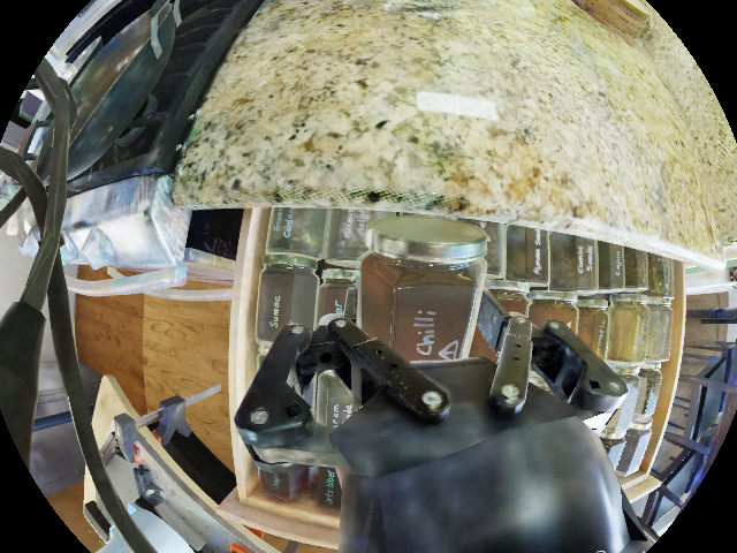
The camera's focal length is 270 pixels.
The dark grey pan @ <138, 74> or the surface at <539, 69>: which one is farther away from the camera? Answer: the surface at <539, 69>
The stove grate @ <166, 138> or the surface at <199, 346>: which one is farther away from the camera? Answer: the surface at <199, 346>
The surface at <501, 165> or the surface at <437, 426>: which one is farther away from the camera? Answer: the surface at <501, 165>
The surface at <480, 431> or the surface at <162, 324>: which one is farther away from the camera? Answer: the surface at <162, 324>
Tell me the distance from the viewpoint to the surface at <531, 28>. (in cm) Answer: 20.0 cm
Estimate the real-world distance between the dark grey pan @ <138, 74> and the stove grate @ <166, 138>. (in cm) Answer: 7.6 cm
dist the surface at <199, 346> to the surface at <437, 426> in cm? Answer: 141.4 cm
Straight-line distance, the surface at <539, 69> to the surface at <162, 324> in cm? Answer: 171.8 cm
